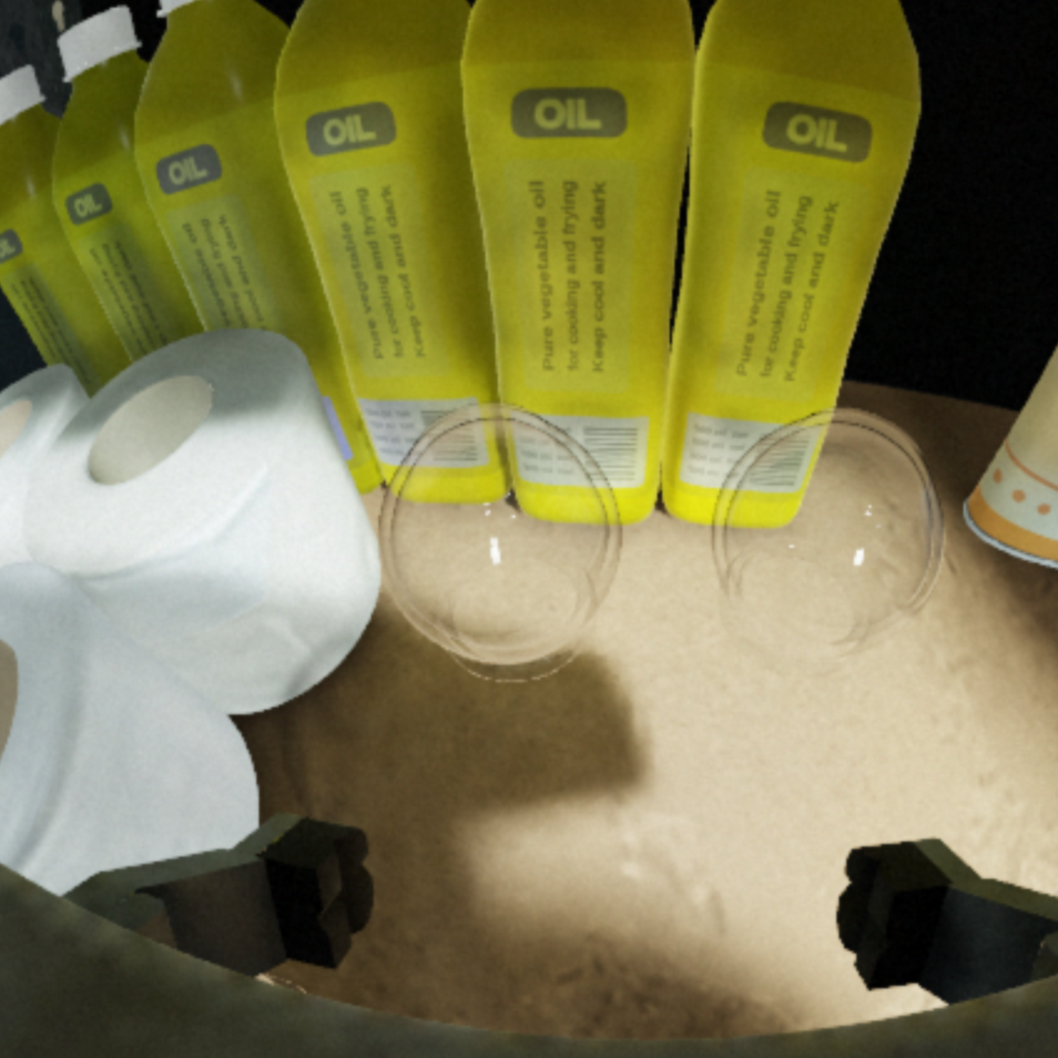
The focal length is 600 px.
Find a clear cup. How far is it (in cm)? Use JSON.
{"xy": [870, 533], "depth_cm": 14.6}
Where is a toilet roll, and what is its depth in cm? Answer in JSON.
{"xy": [252, 613], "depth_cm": 15.5}
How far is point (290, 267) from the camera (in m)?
0.157
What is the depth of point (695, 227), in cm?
14.8
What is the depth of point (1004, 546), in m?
0.241
